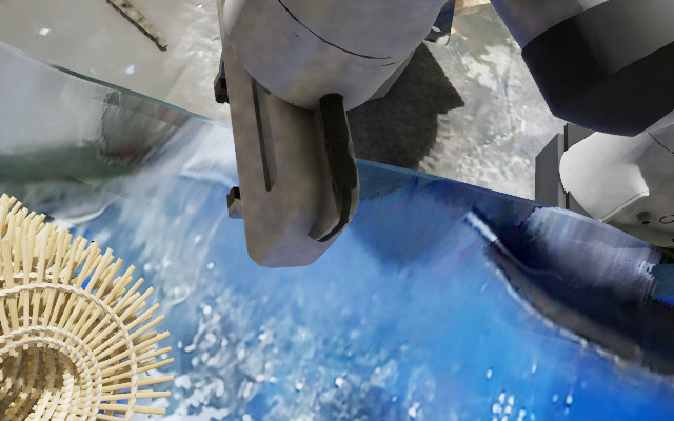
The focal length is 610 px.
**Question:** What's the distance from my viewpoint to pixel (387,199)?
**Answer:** Roughly 0.550 metres.

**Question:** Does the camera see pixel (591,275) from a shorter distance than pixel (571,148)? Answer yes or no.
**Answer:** Yes.

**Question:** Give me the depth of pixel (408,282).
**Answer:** Roughly 0.572 metres.

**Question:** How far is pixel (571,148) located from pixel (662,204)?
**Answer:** Roughly 0.141 metres.

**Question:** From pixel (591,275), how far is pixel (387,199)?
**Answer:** Roughly 0.195 metres.

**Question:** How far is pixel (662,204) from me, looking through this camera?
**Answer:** Roughly 0.750 metres.

